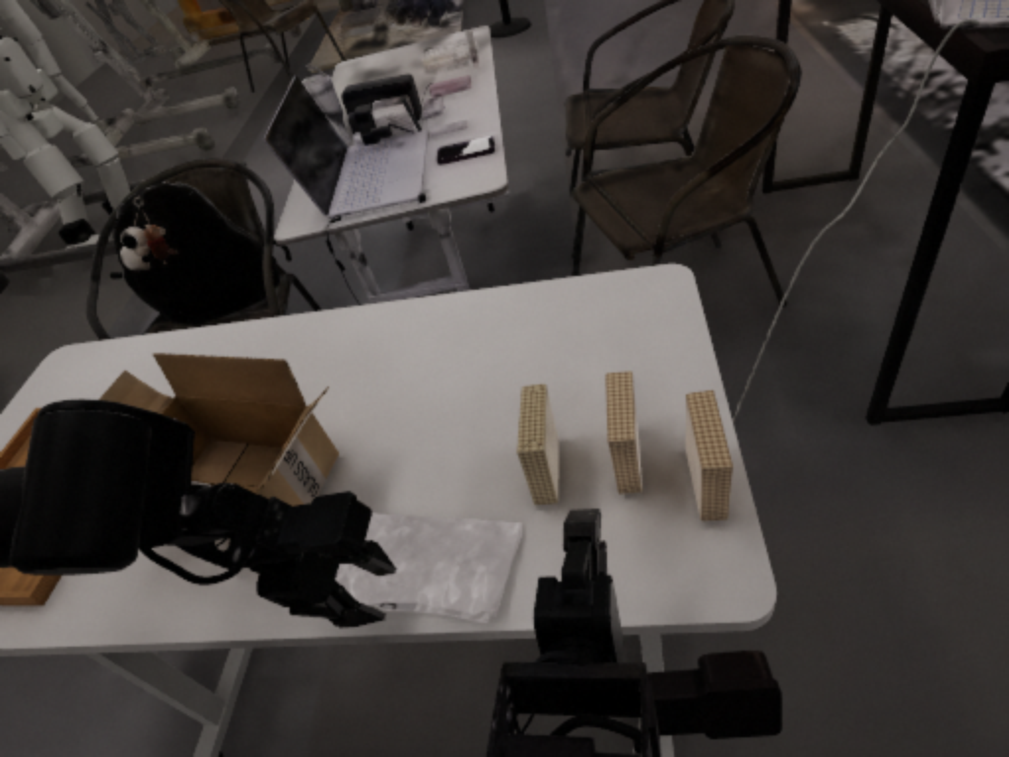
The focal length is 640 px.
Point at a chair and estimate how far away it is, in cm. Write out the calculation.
Position in the image: (751, 85)
Edge pixels: (583, 154), (764, 169)
Size in the image = sqrt((764 - 583)^2 + (169 - 154)^2) = 182 px
True size ≈ 52.4 cm
Distance from the camera = focal length * true size / size in the image = 640 * 52.4 / 182 = 184.3 cm
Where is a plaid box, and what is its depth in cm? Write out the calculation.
Position in the image: (537, 444)
Edge pixels: (536, 504), (539, 384)
Size in the image = sqrt((539 - 536)^2 + (504 - 384)^2) = 120 px
True size ≈ 14.0 cm
Distance from the camera = focal length * true size / size in the image = 640 * 14.0 / 120 = 74.7 cm
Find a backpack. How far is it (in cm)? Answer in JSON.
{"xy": [184, 243], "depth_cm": 170.3}
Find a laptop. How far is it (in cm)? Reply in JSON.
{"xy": [336, 186], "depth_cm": 166.9}
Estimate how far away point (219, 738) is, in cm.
136.2
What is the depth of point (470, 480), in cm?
80.5
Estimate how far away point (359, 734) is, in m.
1.381
